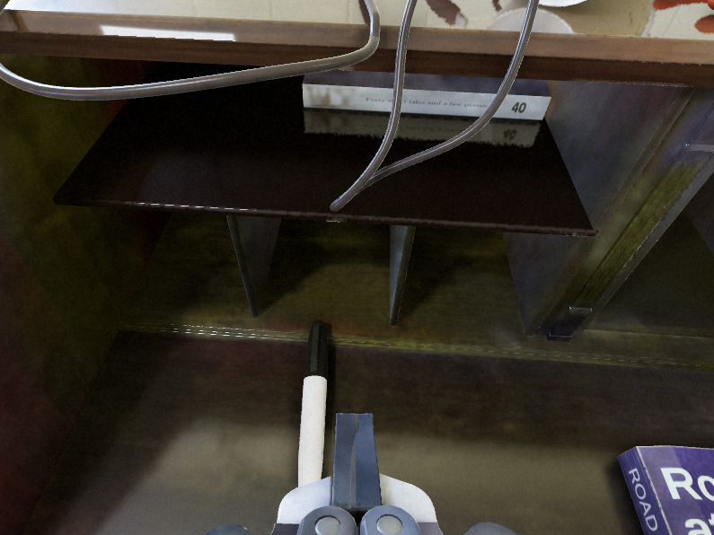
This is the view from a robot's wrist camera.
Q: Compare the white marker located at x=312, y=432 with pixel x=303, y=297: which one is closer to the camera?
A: The white marker located at x=312, y=432 sits closer.
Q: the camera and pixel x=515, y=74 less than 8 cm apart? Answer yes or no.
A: no
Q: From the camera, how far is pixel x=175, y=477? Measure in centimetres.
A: That's 30.2 cm.
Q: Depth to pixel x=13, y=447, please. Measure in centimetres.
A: Estimated at 26.5 cm.
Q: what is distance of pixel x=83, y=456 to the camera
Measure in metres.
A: I'd say 0.307 m.
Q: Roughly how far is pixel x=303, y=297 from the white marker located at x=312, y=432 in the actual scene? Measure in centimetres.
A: About 12.8 cm, straight-line.
